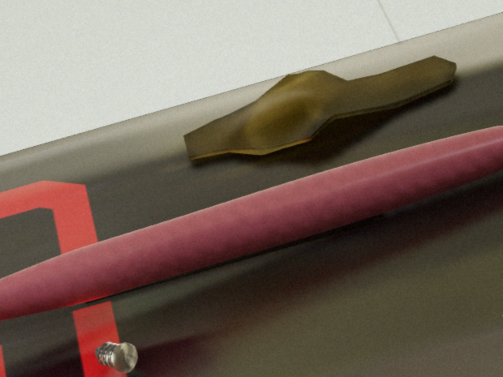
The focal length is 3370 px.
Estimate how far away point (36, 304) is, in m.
0.608
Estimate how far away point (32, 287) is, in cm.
60.8
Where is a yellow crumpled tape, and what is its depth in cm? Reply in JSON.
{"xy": [303, 96], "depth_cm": 67.2}
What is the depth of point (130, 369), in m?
0.592
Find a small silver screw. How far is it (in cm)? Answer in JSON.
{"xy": [129, 356], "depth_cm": 59.1}
